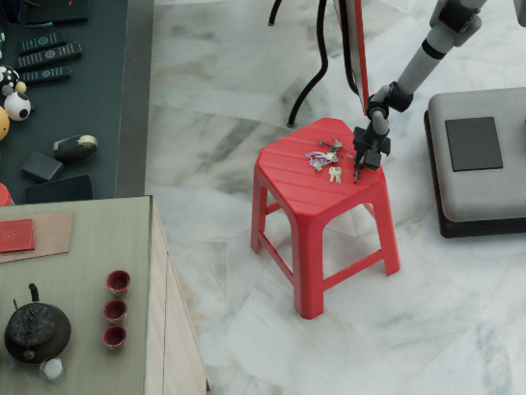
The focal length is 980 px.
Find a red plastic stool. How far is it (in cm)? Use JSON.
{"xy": [276, 161], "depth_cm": 269.6}
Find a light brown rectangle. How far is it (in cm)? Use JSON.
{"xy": [56, 226], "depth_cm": 204.9}
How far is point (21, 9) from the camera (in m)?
2.845
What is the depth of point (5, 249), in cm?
202.0
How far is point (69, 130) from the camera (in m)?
2.641
